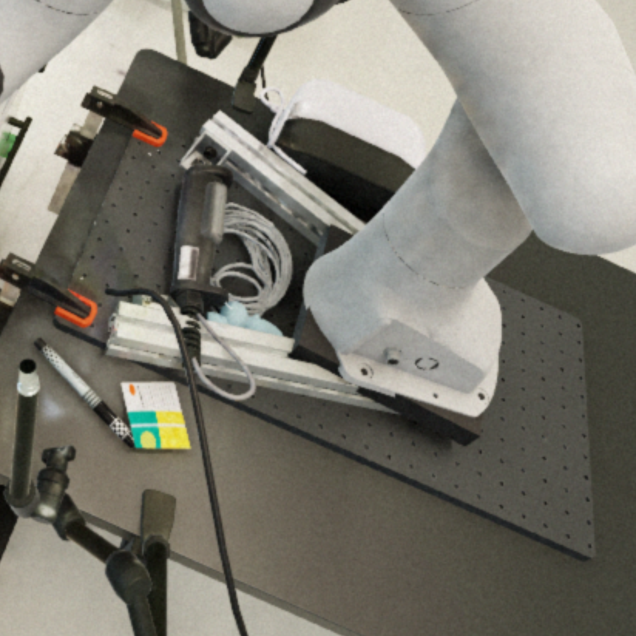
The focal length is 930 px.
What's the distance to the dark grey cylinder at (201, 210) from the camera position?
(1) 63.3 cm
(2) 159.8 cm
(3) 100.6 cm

(3) 100.6 cm

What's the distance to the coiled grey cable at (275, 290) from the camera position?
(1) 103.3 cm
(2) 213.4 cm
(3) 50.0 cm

(1) 103.3 cm

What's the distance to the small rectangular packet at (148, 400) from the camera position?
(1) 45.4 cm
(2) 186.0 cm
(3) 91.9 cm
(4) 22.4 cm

(3) 91.9 cm

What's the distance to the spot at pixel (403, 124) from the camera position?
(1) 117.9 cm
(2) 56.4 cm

(1) 117.9 cm

